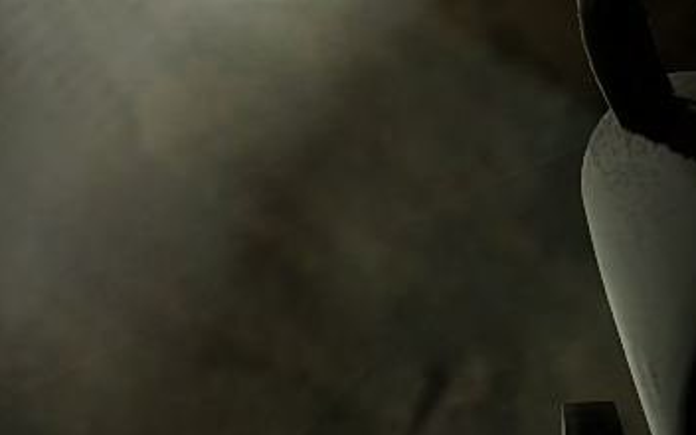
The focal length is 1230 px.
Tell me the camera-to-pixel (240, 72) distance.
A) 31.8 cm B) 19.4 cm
A
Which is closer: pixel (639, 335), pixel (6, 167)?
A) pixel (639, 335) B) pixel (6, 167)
A
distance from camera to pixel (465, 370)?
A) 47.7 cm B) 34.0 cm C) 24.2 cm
B
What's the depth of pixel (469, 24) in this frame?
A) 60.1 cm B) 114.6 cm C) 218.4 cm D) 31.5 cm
D
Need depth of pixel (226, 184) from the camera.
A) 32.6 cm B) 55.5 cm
A
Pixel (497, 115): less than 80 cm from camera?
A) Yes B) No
A
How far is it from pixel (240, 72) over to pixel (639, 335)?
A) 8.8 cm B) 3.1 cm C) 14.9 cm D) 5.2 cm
C
